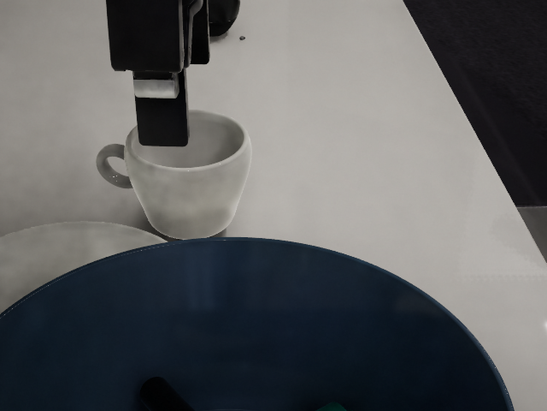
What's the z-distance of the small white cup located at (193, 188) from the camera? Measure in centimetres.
About 41.5 cm from the camera.
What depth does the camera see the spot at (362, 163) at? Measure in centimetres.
Estimated at 52.2 cm.
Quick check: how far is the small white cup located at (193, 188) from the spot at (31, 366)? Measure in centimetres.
roughly 13.6 cm
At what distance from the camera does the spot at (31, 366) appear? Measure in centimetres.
30.4 cm from the camera.
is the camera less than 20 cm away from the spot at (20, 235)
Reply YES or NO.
NO
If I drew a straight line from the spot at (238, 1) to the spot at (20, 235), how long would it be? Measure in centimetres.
It's about 33.2 cm.
